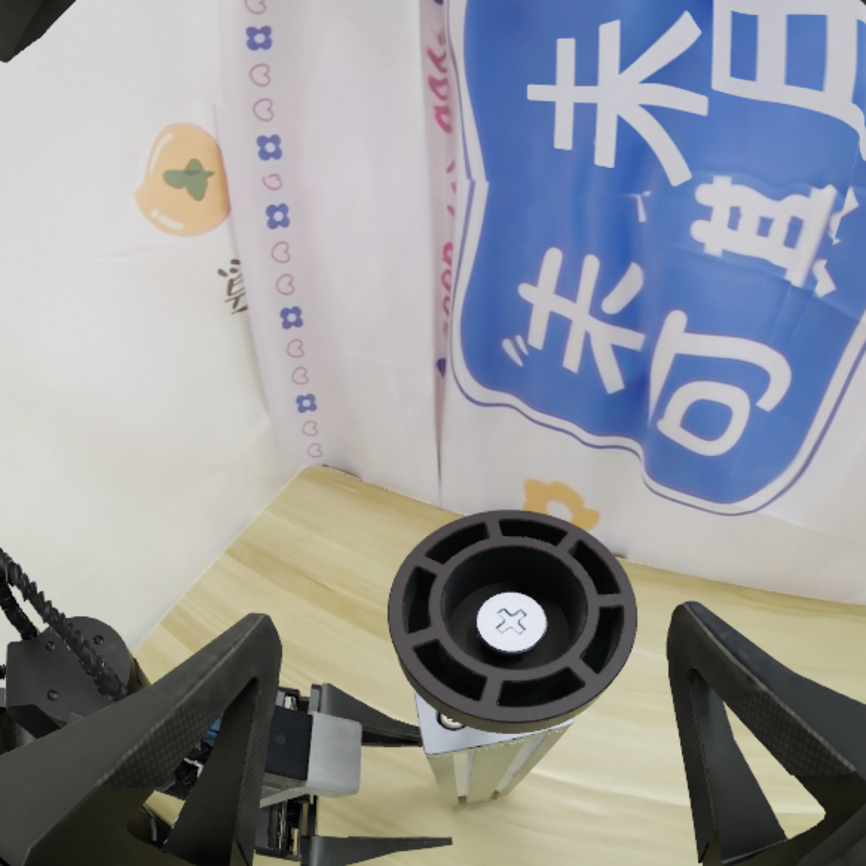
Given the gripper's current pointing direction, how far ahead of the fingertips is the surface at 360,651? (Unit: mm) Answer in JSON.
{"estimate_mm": 234}
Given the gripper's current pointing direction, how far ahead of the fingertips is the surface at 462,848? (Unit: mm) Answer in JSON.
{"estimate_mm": 21}
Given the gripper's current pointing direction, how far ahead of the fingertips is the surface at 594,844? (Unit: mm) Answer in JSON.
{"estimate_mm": 15}
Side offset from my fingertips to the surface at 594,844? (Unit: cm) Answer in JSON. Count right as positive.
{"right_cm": 12.1}
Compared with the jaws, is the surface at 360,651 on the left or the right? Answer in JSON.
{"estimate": "left"}
